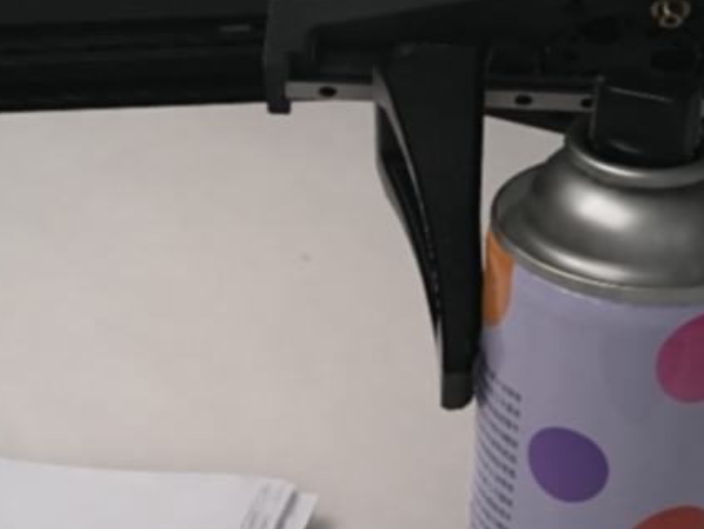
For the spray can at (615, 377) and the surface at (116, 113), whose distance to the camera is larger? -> surface at (116, 113)
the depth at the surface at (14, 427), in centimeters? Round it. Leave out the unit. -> 65
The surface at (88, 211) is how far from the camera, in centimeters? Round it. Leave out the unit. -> 79
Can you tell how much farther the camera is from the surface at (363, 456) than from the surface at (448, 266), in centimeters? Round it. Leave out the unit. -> 22
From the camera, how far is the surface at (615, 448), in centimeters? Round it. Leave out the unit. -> 41
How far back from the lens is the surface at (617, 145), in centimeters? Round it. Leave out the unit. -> 40
